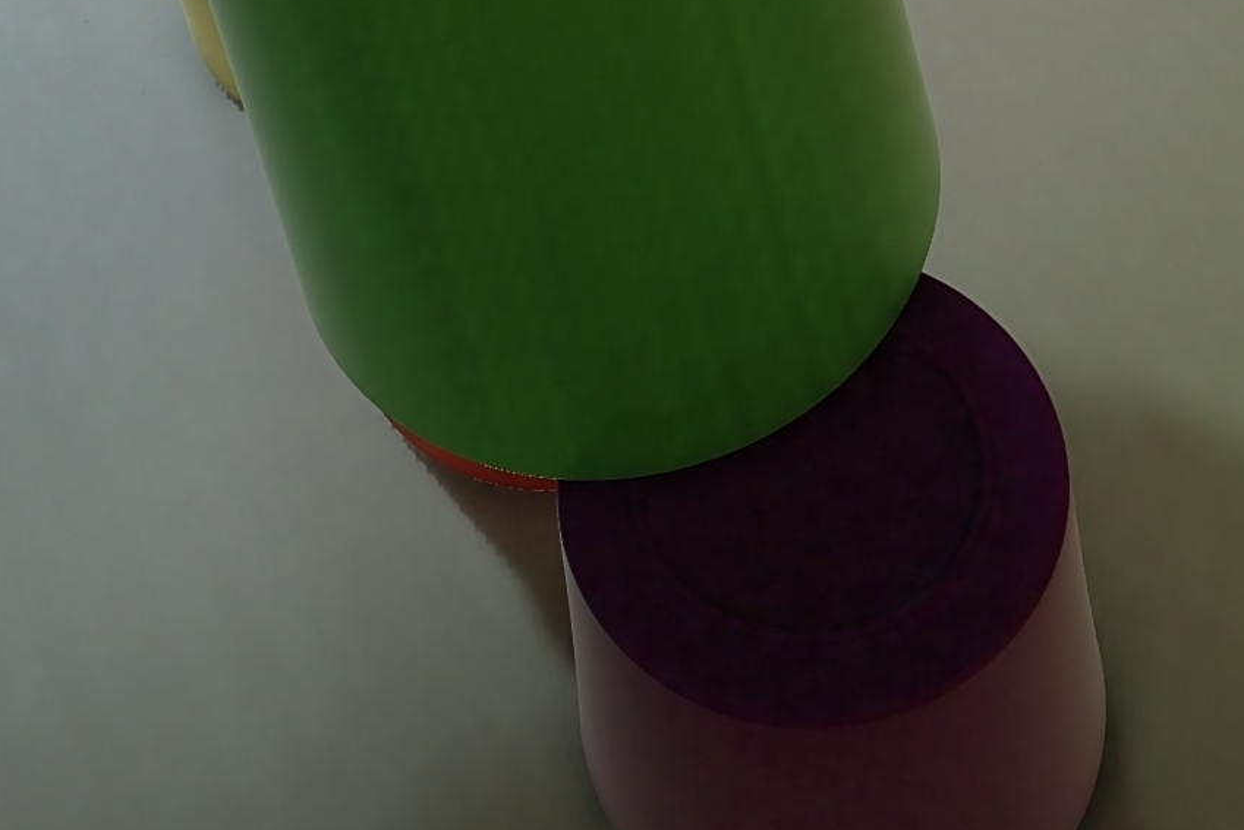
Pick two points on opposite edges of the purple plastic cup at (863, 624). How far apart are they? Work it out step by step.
Real size: about 5.7 cm
Endpoints: (575, 672), (1087, 588)
Size in pixels = sqrt((1087 - 575)^2 + (672 - 588)^2) = 519 px
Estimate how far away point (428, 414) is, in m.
0.175
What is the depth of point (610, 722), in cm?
19.6
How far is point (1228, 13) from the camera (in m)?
0.296
